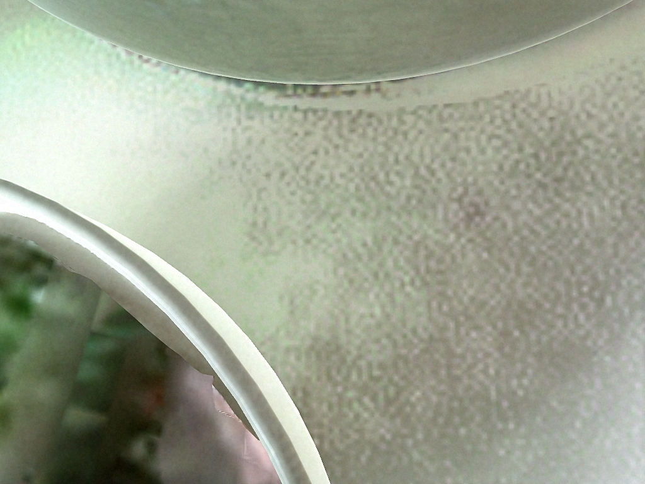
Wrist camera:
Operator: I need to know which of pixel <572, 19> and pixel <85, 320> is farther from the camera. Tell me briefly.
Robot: Pixel <572, 19> is the farther one.
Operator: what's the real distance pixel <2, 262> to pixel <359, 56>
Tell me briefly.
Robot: 7.2 cm
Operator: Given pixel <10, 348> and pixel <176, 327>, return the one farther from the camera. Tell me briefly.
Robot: My answer is pixel <176, 327>.
